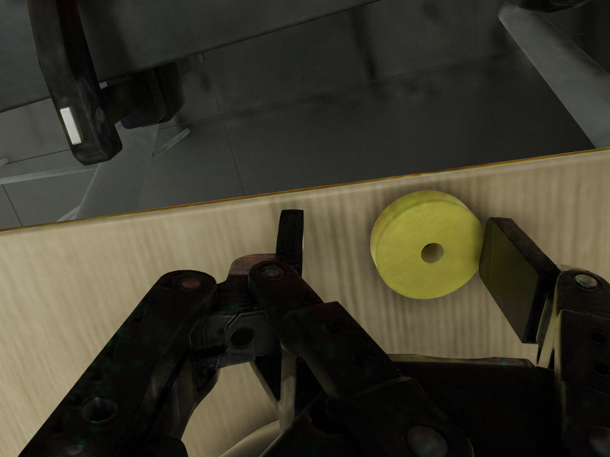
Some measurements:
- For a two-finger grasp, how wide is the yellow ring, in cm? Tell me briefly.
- I'd put it at 3.6 cm.
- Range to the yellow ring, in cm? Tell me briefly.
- Somewhere near 16.9 cm.
